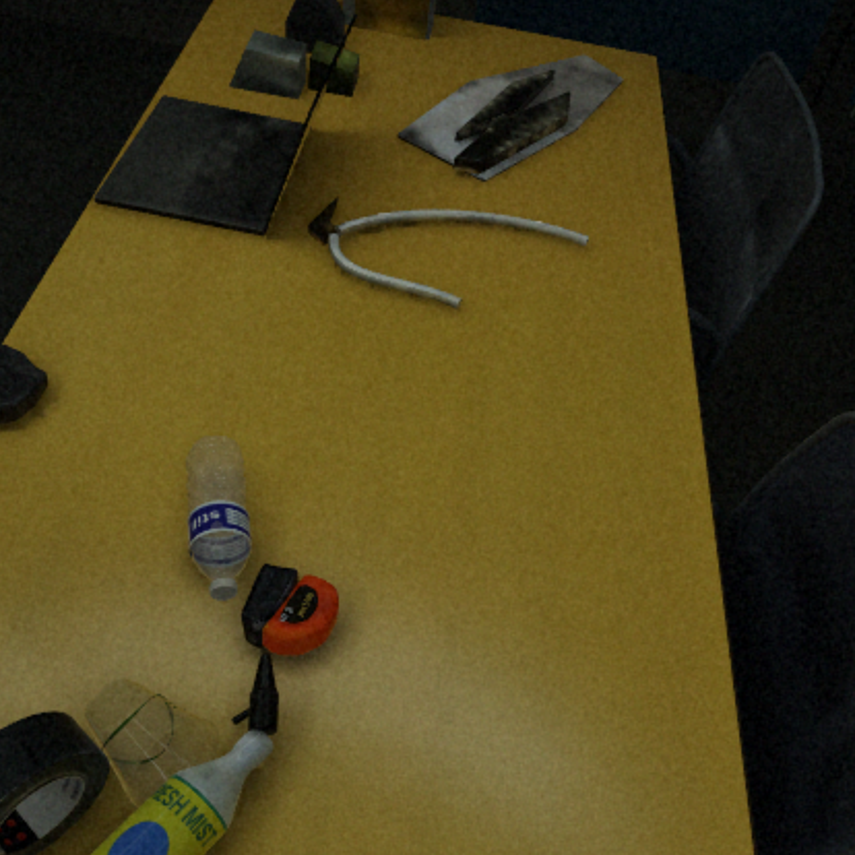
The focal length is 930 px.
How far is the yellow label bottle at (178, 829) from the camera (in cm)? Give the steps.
Real size ≈ 6.4 cm
Opposite edges: (147, 799), (203, 854)
Size in pixels = √((203 − 147)² + (854 − 799)²) = 78 px
Depth = focal length × real size ÷ size in pixels = 930 × 6.4 ÷ 78 = 76.3 cm
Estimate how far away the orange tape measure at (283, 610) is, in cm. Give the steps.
Real size ≈ 8.7 cm
Opposite edges: (248, 598), (332, 628)
Size in pixels = √((332 − 248)² + (628 − 598)²) = 89 px
Depth = focal length × real size ÷ size in pixels = 930 × 8.7 ÷ 89 = 90.9 cm
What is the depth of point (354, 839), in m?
0.819
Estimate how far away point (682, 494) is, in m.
1.145
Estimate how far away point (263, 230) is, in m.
1.333
